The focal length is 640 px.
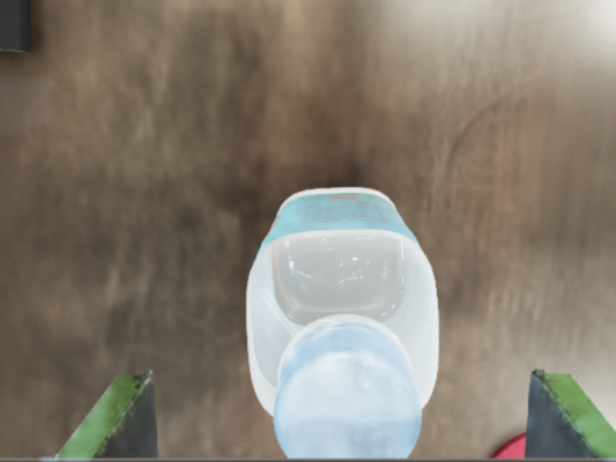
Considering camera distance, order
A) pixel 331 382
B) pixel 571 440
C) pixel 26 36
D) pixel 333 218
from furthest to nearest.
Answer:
pixel 26 36 > pixel 333 218 > pixel 331 382 > pixel 571 440

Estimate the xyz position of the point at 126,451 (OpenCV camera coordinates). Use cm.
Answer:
(-3.3, 4.0, 11.6)

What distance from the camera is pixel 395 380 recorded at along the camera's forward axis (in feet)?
0.427

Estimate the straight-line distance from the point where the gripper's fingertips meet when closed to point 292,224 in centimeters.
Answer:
7.5

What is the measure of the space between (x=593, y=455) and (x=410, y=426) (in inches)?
1.60

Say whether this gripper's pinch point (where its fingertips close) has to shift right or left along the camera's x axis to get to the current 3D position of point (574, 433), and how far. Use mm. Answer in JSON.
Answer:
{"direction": "right", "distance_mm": 38}

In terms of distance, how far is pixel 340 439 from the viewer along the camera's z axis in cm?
13.3

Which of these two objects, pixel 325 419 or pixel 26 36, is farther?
pixel 26 36

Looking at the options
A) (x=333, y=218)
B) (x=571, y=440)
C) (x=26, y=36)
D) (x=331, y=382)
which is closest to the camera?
(x=571, y=440)

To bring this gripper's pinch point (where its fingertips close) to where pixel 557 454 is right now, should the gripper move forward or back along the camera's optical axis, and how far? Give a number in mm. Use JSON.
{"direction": "back", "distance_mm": 29}

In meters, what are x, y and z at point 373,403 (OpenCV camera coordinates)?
(0.014, 0.036, 0.131)

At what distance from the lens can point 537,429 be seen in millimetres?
127

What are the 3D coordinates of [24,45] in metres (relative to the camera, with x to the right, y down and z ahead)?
(-0.124, -0.081, 0.285)

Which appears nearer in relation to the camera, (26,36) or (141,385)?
(141,385)

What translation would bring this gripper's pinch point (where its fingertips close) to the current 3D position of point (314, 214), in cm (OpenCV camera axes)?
(-0.5, -4.4, 7.6)

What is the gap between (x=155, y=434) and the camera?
0.135 m

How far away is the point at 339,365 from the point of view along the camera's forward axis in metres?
0.130

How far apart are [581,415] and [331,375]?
4.8 centimetres

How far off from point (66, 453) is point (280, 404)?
0.044 m

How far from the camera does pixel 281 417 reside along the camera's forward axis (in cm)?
13.3

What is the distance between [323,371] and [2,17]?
23.3cm

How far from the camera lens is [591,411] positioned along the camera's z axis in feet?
0.372

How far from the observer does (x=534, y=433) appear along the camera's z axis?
0.425 ft

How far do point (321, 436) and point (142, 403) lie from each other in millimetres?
37

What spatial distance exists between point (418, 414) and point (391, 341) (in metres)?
0.019

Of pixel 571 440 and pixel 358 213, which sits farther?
pixel 358 213

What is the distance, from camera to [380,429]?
13.3cm
